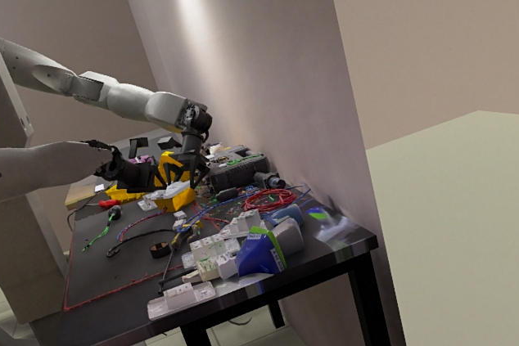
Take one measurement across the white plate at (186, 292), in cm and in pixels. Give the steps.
Actual size ≈ 11.8 cm
Opposite edges: (147, 309), (212, 286)
Size in the image = √((212 − 147)² + (309 − 286)²) = 69 px
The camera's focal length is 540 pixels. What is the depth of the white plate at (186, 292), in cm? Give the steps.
Depth = focal length × actual size / size in the image = 540 × 11.8 / 69 = 92.3 cm
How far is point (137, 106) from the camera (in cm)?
162.8
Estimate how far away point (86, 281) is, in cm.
115.2
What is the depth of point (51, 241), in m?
1.500
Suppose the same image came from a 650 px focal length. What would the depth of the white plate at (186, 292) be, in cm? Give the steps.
Depth = focal length × actual size / size in the image = 650 × 11.8 / 69 = 111.2 cm
